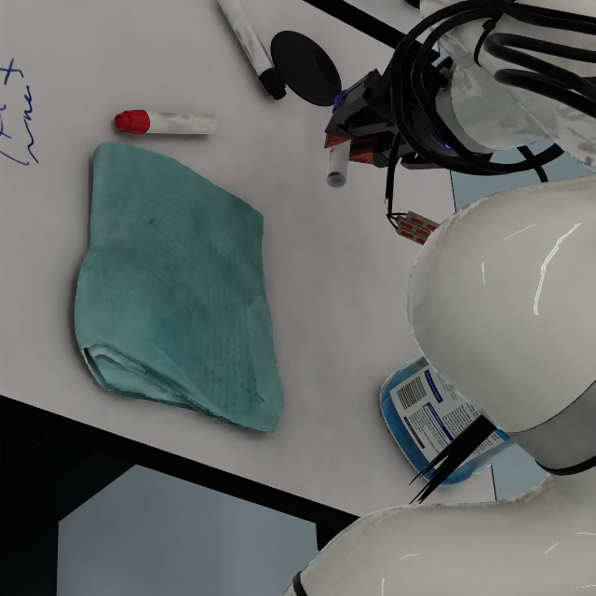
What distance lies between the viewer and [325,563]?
86.2cm

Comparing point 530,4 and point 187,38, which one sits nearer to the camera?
point 530,4

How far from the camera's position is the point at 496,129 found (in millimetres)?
1273

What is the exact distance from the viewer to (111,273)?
135.0 cm

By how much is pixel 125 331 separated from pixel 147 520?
105.2cm

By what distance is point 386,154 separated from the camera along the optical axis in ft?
4.94

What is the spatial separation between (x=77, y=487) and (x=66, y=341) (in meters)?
0.83

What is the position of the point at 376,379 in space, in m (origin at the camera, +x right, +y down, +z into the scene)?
(0.071, 0.073, 1.543)

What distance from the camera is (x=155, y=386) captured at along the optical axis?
53.04 inches

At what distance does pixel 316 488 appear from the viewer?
142.1 cm

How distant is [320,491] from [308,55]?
1.664 feet

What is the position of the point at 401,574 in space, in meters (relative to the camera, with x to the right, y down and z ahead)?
(0.051, 0.135, 0.835)

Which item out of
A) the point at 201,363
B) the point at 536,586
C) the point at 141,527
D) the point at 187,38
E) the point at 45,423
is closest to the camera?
the point at 536,586

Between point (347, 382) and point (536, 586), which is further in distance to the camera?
point (347, 382)

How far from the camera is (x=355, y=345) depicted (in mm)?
1548

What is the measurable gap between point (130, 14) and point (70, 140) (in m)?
0.19

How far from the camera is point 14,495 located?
2.17 m
